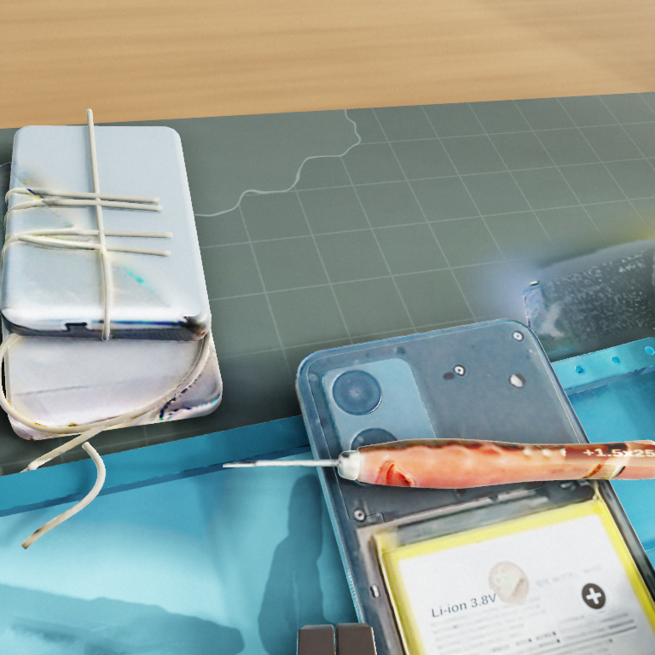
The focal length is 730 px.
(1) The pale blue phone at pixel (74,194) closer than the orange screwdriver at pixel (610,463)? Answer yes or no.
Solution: No.
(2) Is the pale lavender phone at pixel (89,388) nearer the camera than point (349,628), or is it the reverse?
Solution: Going with point (349,628).
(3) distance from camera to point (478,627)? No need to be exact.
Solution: Roughly 17 cm.
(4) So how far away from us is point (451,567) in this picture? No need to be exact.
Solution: About 18 cm.
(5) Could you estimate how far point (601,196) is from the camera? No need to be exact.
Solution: Roughly 31 cm.
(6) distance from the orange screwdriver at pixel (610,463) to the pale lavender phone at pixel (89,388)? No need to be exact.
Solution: Estimated: 15 cm.
